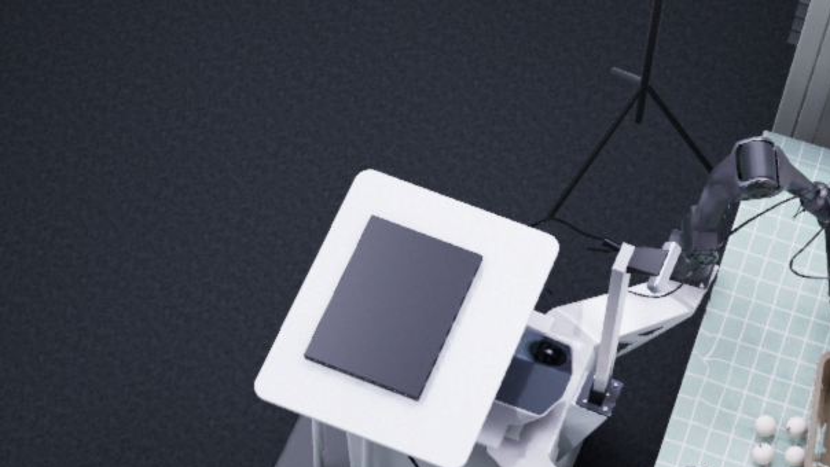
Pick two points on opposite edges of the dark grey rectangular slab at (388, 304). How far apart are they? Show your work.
Physical size ≈ 23.2 cm
Opposite edges: (338, 281), (449, 332)
Apparent size = √((449 − 338)² + (332 − 281)²) = 122 px
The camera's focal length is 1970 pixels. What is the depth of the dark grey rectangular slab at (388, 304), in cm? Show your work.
Depth = focal length × physical size / apparent size = 1970 × 23.2 / 122 = 374.6 cm
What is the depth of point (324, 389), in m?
3.62
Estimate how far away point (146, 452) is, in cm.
442.4
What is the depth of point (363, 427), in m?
3.60
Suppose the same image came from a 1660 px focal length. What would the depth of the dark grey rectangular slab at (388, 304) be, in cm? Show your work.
Depth = focal length × physical size / apparent size = 1660 × 23.2 / 122 = 315.7 cm
